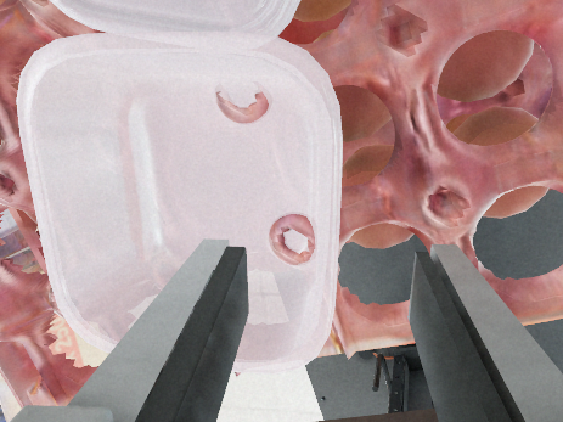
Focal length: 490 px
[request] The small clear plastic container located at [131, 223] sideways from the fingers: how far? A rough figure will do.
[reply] 6 cm to the left
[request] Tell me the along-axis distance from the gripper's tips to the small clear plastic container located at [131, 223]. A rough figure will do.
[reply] approximately 7 cm
